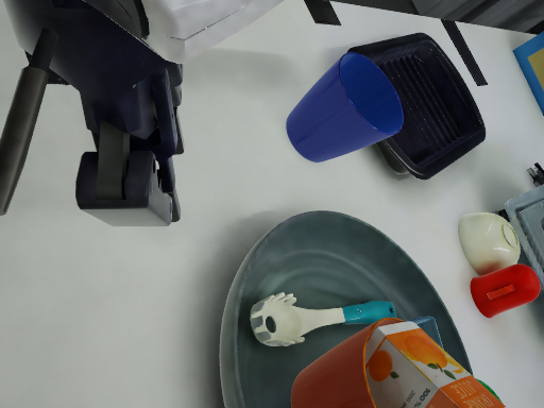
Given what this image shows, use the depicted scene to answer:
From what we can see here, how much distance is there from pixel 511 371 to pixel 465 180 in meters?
0.228

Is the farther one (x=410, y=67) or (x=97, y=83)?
(x=410, y=67)

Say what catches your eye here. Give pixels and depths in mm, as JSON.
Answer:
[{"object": "upturned cream bowl", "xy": [485, 238], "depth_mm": 672}, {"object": "pasta server", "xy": [286, 325], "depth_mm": 448}, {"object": "blue cup", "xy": [370, 101], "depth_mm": 565}]

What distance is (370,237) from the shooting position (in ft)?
1.721

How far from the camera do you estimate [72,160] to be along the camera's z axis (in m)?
0.397

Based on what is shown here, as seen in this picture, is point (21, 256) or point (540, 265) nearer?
point (21, 256)

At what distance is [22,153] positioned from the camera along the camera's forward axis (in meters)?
0.167

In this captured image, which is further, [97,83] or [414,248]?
[414,248]

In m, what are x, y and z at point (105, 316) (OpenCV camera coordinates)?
(-0.096, 0.065, 0.368)

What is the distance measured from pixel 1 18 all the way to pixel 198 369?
25.4 cm

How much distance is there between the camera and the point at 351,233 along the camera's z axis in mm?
518

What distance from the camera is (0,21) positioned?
40.4 cm

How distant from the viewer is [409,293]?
546mm

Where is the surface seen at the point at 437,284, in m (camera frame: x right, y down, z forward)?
(0.161, 0.078, 0.620)

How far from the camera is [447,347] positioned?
538mm

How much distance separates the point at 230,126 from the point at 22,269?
216mm

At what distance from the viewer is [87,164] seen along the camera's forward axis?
23.9 centimetres

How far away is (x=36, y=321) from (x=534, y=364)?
0.545m
